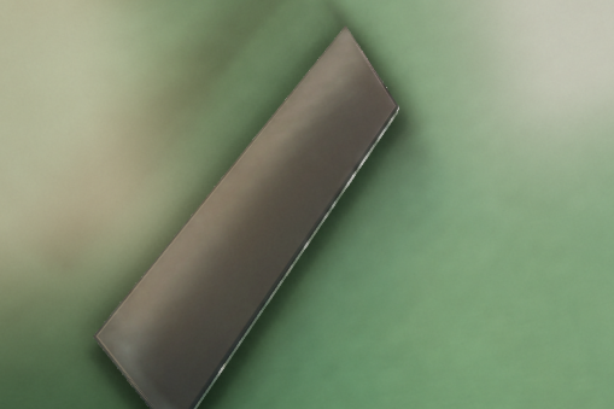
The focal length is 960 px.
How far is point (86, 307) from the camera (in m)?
0.278
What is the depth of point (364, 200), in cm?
29.5
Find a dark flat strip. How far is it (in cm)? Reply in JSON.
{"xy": [196, 338], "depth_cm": 27.1}
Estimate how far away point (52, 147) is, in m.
0.287
